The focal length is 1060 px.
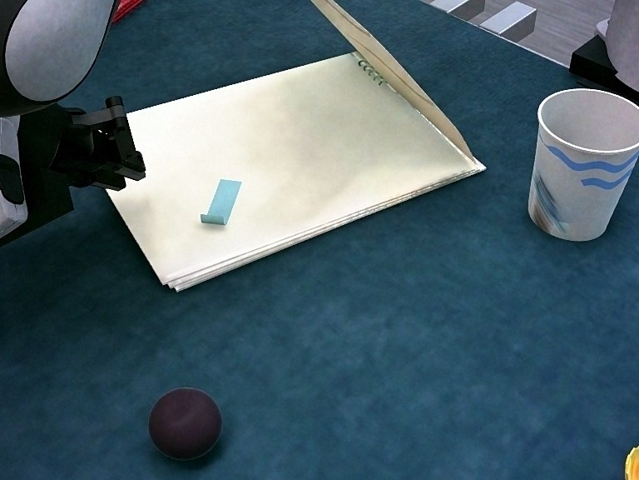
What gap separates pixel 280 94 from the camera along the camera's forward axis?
99.4 centimetres

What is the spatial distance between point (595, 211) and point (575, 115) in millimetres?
81

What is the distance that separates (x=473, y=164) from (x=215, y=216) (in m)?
0.234

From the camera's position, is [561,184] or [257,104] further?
[257,104]

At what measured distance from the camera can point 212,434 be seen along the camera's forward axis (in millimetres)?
669

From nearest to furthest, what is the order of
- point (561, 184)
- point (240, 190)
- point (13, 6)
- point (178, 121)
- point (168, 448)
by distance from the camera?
point (13, 6) → point (168, 448) → point (561, 184) → point (240, 190) → point (178, 121)

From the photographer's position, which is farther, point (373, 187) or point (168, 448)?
point (373, 187)

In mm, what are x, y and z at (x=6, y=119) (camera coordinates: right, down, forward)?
(-193, -74, 654)

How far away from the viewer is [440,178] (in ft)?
2.943

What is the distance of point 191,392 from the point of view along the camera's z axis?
2.222ft

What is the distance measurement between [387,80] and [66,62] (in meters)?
0.489

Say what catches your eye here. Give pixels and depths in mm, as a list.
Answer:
- light blue bent strip [221,202]: 871 mm

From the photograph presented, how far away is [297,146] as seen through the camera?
0.931 metres

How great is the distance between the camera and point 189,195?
2.883 feet

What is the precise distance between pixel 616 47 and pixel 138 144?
1.499 feet

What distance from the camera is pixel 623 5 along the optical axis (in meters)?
0.994

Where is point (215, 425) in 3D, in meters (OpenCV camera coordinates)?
(-0.066, 0.117, 0.672)

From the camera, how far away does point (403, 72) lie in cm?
81.0
